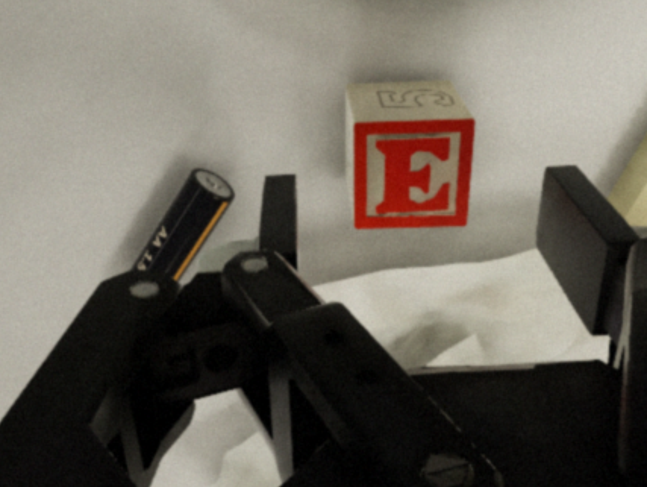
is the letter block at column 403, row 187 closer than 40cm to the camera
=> yep
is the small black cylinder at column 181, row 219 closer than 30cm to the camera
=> yep
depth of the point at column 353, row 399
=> 8.8cm
